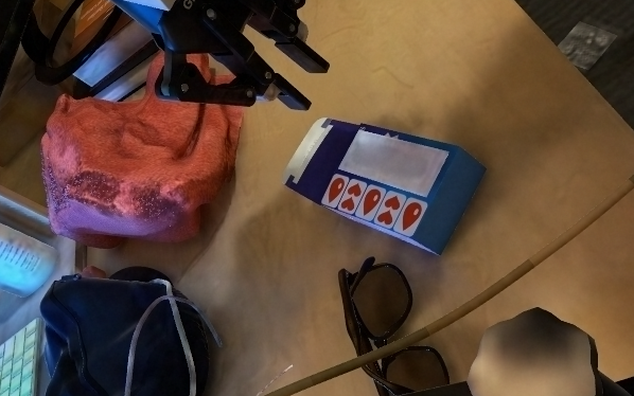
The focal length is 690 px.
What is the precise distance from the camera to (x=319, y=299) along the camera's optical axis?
0.537 m

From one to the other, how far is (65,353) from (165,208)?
16.8 centimetres

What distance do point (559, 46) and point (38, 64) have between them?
41.48 inches

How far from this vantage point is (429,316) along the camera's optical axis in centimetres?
46.3

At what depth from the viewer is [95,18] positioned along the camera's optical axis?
96.4cm

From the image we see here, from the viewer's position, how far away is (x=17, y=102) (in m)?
1.039

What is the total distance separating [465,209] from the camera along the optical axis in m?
0.483

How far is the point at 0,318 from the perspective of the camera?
86.3cm

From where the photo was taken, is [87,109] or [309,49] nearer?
[309,49]

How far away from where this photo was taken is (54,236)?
86.4 centimetres

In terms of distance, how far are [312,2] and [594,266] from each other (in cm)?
46.6

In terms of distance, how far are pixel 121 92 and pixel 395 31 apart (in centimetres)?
47.1

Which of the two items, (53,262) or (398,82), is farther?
(53,262)

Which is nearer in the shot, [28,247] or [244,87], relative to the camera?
[244,87]

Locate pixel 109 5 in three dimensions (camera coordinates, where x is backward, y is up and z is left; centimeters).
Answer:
(-95.2, 26.6, 28.7)

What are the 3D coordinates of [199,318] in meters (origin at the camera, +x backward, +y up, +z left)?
(-0.608, -0.106, 0.104)

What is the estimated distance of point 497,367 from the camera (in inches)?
7.17
